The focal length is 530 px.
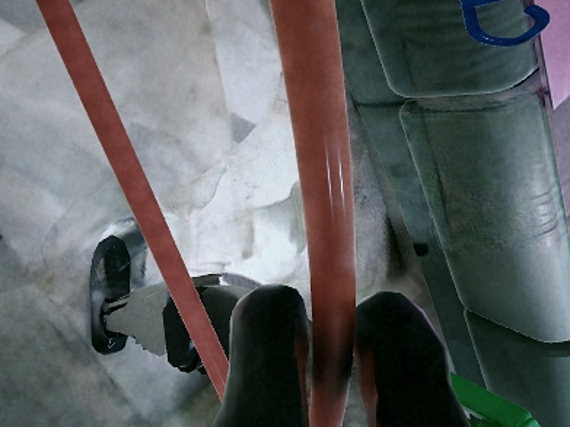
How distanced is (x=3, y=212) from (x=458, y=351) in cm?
108.8

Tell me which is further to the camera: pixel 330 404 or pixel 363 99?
pixel 363 99

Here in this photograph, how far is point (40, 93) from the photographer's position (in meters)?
0.77

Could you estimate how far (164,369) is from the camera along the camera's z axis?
0.91 m

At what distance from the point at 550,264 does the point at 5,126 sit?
0.87 meters

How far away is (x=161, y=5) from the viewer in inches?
34.24

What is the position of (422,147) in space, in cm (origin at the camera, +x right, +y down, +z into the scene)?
(24.7, -11.8, 94.6)

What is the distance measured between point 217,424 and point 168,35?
0.88 meters

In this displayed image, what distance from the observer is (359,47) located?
1007mm

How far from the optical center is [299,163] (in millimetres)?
77

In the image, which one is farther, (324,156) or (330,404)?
(330,404)

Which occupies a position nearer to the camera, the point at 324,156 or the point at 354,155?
the point at 324,156

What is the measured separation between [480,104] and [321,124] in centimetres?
81.7

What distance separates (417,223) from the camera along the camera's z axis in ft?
3.89

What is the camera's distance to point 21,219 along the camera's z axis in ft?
2.51

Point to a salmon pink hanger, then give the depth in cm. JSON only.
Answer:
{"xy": [328, 130], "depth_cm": 7.2}

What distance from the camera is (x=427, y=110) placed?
0.91 m

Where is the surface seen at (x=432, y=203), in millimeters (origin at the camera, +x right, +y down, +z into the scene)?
(285, -19, 1008)
